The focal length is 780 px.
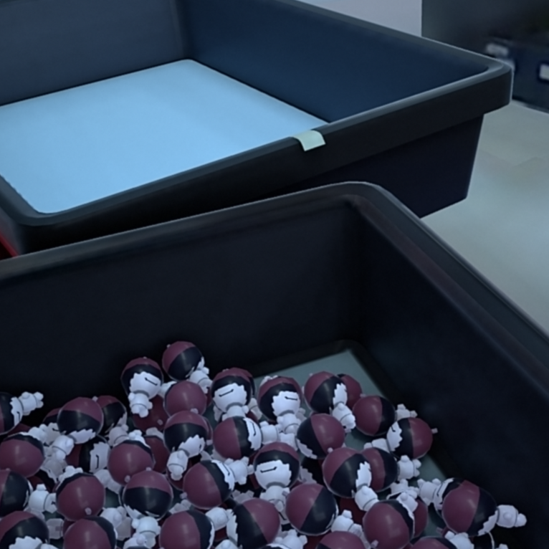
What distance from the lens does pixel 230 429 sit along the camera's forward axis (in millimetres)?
306

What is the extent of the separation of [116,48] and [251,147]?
25.2 centimetres

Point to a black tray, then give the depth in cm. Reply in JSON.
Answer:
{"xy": [393, 127], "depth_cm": 44.4}

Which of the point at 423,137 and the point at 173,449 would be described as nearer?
the point at 173,449

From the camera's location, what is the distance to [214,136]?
65.5 centimetres

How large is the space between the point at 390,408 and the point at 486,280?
7.7 cm

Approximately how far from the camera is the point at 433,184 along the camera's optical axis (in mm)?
509

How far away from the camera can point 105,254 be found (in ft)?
1.138

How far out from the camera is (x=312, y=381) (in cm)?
32.7

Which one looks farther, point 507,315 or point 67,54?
point 67,54

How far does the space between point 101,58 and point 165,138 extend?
0.616ft

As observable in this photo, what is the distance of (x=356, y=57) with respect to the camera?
0.603m

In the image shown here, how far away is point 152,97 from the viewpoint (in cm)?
75.0

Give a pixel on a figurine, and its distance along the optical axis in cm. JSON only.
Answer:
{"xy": [245, 441], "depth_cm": 30.5}

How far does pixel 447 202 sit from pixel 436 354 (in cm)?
22.8

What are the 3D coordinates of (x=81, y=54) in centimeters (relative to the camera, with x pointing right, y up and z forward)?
(-18.4, 21.0, 78.7)

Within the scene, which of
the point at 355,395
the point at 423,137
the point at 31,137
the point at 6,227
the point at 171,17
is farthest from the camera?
the point at 171,17

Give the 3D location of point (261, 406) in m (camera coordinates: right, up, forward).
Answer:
(-0.005, -0.055, 0.325)

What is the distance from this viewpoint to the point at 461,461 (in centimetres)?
31.5
